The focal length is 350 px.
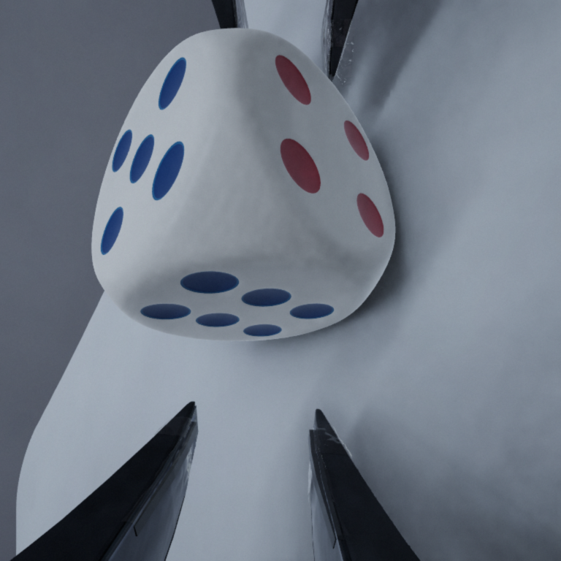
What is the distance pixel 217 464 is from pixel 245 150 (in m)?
0.14

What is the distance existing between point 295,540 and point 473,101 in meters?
0.17

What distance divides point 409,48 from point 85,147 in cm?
59.1

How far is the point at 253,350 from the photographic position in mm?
166

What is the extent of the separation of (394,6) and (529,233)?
5.49 inches

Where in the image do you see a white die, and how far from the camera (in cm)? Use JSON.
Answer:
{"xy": [294, 189], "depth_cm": 8.0}

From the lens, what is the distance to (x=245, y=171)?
0.07m

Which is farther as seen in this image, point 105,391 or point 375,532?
point 105,391

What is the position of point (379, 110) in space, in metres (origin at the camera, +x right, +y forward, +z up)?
(0.044, 0.155, 0.076)

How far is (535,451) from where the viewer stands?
0.276 ft

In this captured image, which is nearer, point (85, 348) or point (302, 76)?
point (302, 76)

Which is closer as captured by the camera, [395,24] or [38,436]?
[395,24]

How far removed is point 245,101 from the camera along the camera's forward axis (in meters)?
0.08

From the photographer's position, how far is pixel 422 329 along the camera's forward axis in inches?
4.41

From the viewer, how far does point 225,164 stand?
75 mm

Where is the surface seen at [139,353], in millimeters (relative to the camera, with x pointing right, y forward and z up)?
(-102, 252, -53)

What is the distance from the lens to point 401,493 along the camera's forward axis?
102 mm

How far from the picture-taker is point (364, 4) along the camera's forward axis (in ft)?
0.61
